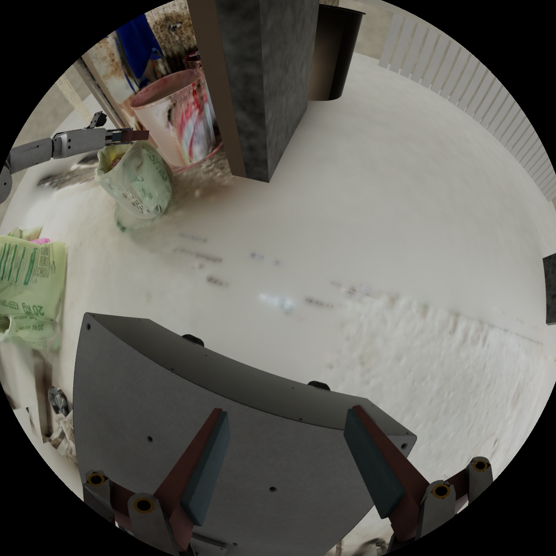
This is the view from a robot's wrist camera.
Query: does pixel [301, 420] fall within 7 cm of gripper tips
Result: no
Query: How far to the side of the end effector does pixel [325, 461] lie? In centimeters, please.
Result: The lateral offset of pixel [325, 461] from the gripper fingertips is 5.6 cm to the right.
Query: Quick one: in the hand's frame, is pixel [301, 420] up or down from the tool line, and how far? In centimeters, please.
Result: The TCP, moving up or down in the end effector's frame to center on pixel [301, 420], needs to go 8.8 cm down.
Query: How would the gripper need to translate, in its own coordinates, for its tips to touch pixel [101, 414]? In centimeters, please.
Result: Seen from the gripper's frame, the fingertips reach pixel [101, 414] by moving 29.2 cm to the left, 14.0 cm down and 10.2 cm forward.
